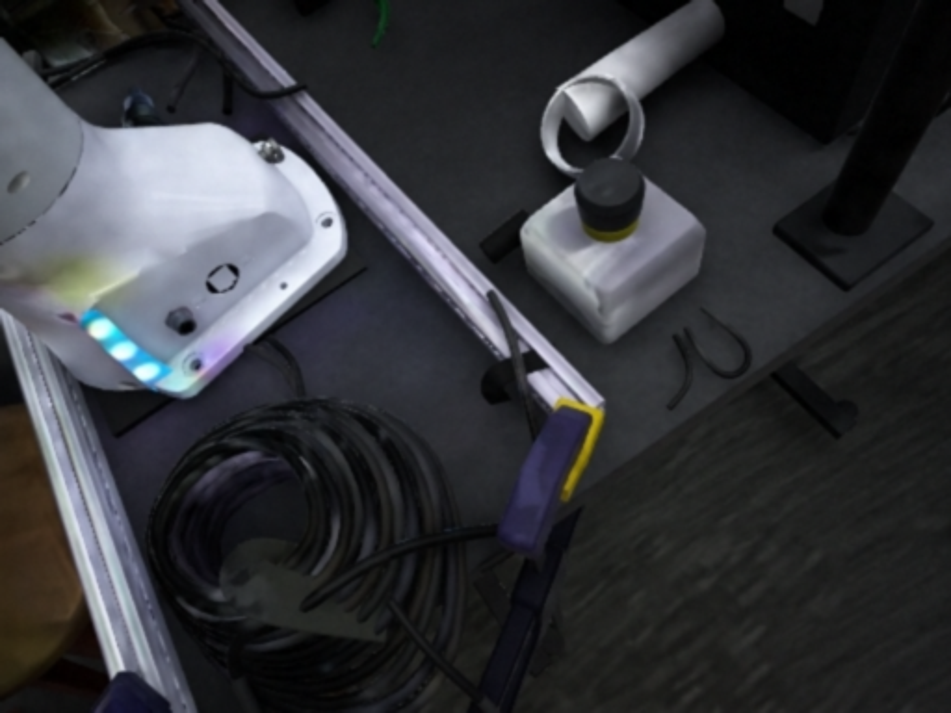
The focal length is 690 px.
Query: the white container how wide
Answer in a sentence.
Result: The span of the white container from edge to edge is 9.0 centimetres.
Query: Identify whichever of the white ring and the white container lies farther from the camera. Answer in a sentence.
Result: Of the white ring and the white container, the more distant from the viewpoint is the white ring.
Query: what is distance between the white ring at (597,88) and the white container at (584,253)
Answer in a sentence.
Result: The distance separating the white ring at (597,88) and the white container at (584,253) is roughly 13.6 centimetres.
